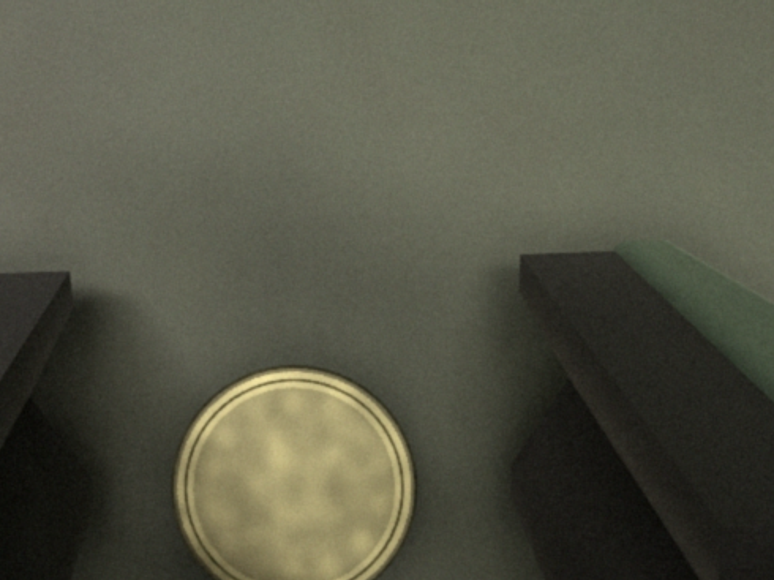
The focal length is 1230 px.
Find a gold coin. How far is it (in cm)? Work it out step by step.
Location: (275, 484)
Opposite edges: (170, 487), (416, 487)
Size in the image = 416 - 170 = 246 px
True size ≈ 2.2 cm
Depth = focal length * true size / size in the image = 1230 * 2.2 / 246 = 11.0 cm
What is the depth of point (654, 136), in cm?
11.2
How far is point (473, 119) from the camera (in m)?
0.112
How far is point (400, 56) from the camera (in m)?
0.112
